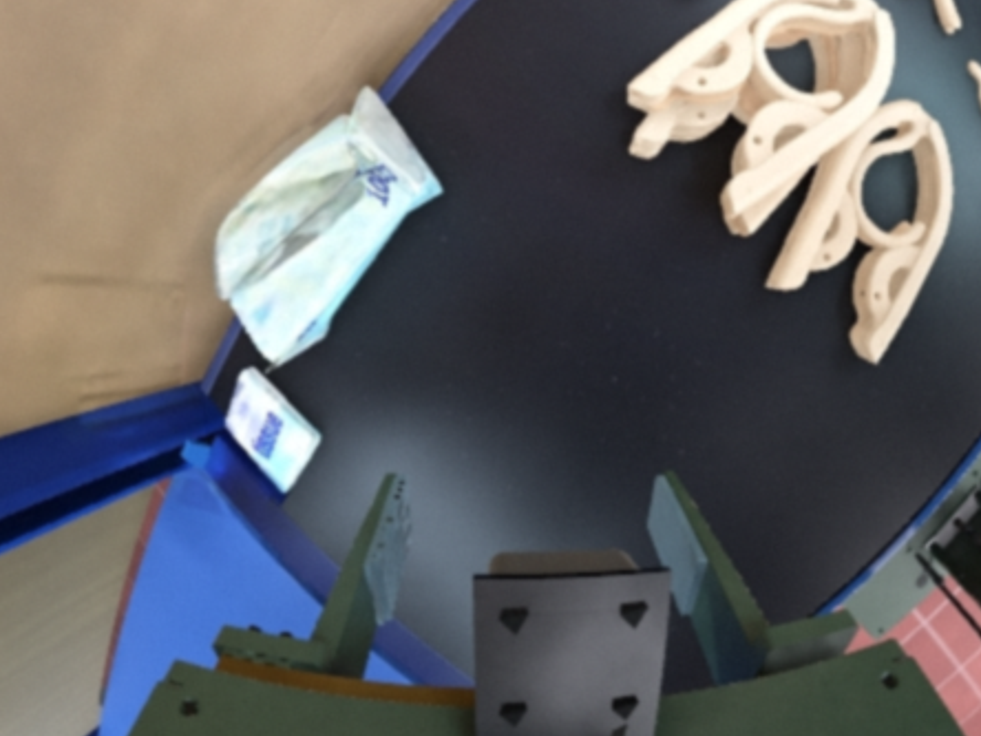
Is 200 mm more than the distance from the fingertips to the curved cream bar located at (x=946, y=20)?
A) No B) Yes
A
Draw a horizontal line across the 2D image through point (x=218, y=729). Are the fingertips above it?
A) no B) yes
B
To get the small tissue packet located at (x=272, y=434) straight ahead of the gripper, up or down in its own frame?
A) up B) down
B
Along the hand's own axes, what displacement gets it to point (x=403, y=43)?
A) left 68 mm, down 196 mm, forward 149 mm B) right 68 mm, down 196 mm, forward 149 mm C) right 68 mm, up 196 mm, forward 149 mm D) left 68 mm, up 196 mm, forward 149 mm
D
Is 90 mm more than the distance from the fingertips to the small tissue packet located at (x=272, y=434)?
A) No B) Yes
A
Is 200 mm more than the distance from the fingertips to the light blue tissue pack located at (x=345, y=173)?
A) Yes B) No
A
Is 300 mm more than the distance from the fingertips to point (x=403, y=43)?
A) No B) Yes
B
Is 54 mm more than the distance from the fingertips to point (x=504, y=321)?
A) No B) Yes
A
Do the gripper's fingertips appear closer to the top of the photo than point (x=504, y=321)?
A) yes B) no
B
